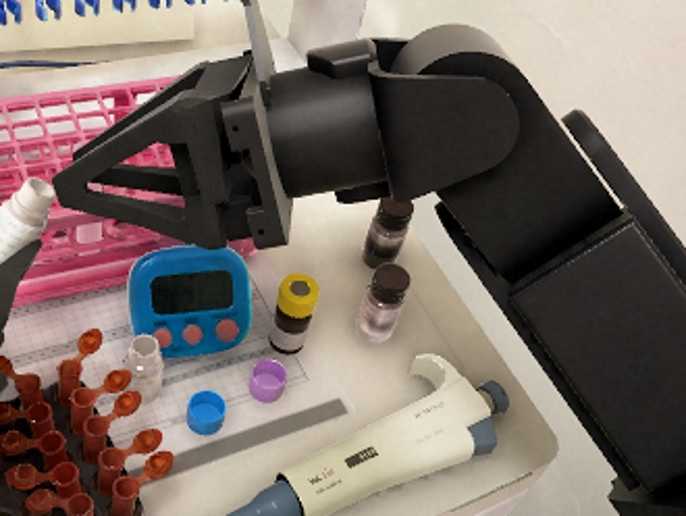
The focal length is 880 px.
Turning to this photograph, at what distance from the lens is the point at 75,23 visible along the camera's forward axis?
67.8cm

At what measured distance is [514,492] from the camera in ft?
1.75

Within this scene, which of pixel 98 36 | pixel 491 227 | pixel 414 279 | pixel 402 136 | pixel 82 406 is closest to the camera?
pixel 402 136

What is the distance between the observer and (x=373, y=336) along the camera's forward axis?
21.56 inches

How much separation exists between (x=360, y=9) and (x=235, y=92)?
0.881ft

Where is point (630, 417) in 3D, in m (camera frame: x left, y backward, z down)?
(-0.120, -0.384, 0.066)

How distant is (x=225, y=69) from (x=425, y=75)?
0.10 m

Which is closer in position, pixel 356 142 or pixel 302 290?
pixel 356 142

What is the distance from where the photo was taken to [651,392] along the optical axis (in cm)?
38.1

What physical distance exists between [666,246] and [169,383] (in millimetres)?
275

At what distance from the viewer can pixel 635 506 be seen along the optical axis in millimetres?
400

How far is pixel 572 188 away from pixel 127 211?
190mm

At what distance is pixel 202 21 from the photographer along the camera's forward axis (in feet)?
2.45

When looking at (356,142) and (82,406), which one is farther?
(82,406)

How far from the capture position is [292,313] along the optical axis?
50.2 centimetres

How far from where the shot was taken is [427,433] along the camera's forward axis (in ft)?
1.61

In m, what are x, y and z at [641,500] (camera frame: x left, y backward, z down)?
(-0.127, -0.396, 0.104)
